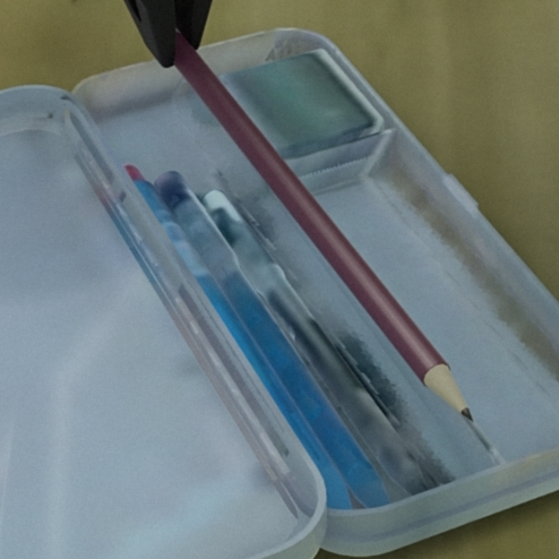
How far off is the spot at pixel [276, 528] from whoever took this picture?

Somewhere near 42.9 centimeters.

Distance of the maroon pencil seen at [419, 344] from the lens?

Maybe 41.9 centimeters.

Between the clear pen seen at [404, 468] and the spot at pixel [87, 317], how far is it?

Roughly 10.2 centimeters in a straight line.

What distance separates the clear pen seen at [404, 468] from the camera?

44.3 centimeters.

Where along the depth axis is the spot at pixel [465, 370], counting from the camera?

Its depth is about 48.1 centimeters.

